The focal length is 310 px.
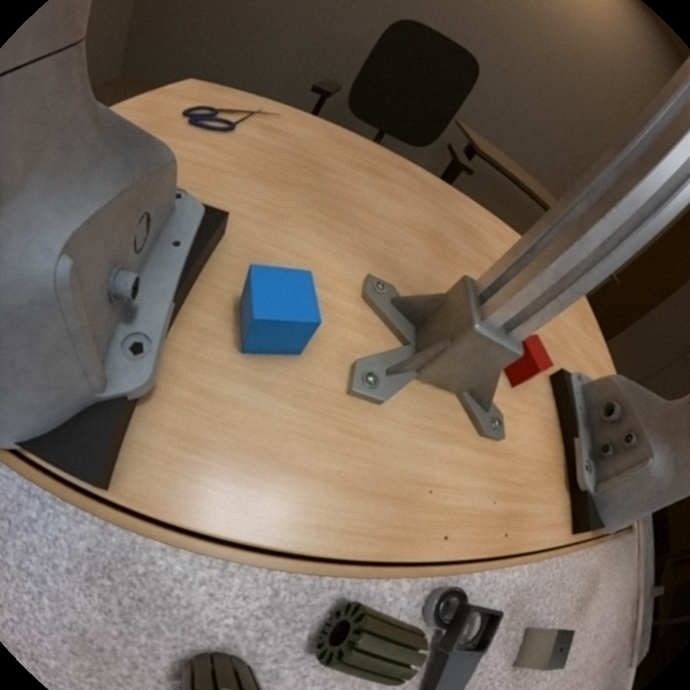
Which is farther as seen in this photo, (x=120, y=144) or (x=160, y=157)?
(x=160, y=157)

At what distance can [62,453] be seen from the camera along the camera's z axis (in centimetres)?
9.5

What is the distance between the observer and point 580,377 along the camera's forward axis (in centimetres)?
34.3

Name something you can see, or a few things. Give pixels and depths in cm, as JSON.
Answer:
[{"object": "dark grey bracket", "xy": [450, 657], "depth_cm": 11.2}, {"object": "scissors", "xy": [195, 120], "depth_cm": 30.8}, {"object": "square grey metal block", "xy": [540, 641], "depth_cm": 13.1}, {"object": "stator", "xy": [390, 660], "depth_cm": 9.4}]

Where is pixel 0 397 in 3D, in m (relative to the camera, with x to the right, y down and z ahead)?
(-0.134, 0.021, 0.067)

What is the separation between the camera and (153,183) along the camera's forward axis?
0.410 feet

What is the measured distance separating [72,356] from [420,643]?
19.9cm

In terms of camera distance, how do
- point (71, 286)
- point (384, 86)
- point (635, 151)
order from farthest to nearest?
point (384, 86) → point (635, 151) → point (71, 286)

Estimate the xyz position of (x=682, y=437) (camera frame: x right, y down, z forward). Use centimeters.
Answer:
(33.5, 9.2, 17.0)

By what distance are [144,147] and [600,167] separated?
0.786ft

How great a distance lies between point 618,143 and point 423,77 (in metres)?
1.350

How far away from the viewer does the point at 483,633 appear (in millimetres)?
131

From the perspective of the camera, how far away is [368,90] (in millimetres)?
1031

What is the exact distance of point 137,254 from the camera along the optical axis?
0.136 meters

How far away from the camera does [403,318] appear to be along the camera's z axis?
259 millimetres

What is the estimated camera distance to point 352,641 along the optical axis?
9.6 centimetres

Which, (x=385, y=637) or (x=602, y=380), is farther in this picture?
(x=602, y=380)

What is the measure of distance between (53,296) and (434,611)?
0.236m
